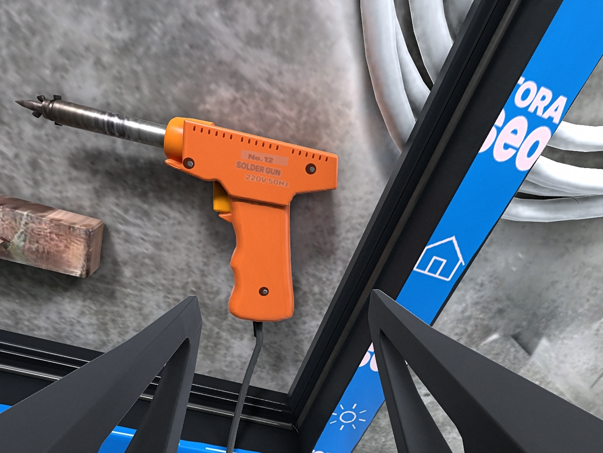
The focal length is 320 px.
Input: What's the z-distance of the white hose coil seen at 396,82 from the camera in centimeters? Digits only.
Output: 17.8
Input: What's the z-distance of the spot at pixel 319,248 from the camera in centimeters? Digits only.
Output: 24.8
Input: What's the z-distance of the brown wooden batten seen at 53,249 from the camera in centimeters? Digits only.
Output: 21.5
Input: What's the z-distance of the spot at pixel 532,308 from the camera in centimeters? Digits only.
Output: 28.6
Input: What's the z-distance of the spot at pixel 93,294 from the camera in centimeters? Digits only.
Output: 25.1
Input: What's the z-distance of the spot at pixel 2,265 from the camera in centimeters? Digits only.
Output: 23.6
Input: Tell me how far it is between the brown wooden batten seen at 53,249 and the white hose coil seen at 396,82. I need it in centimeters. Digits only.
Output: 24.5
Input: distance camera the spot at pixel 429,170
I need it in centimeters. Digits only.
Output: 18.0
